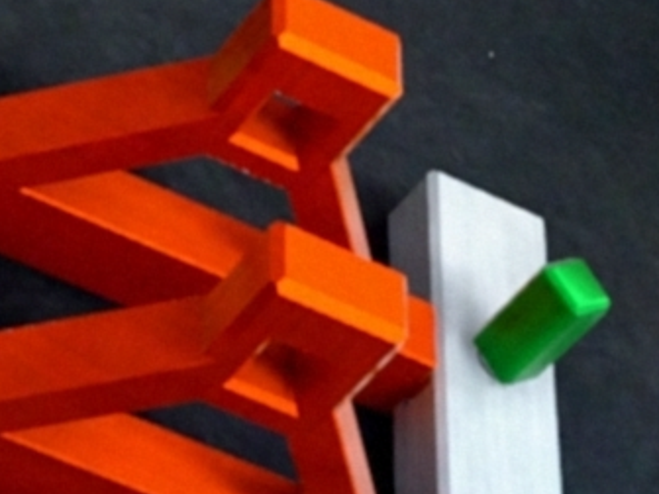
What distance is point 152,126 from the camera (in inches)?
15.07

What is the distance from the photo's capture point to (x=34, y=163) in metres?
0.387

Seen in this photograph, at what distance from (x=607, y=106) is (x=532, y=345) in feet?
0.277

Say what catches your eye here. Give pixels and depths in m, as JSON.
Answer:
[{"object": "green peg", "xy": [546, 338], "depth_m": 0.410}]

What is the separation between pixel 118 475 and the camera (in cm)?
37.0

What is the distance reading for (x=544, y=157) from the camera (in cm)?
47.1

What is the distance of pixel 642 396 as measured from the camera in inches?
17.76

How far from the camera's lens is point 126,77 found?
38.9cm

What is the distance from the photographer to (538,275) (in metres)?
0.409

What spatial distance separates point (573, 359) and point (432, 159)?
0.033m

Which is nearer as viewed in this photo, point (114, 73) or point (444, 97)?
point (114, 73)

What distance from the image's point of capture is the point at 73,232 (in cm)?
39.5

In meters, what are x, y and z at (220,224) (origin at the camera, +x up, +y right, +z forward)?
(0.003, -0.013, 0.406)

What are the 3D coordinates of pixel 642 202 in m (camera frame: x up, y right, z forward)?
(0.006, 0.044, 0.478)

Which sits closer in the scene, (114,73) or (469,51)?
(114,73)

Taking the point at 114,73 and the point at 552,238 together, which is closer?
the point at 114,73

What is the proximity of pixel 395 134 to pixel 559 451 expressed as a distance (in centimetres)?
5.1
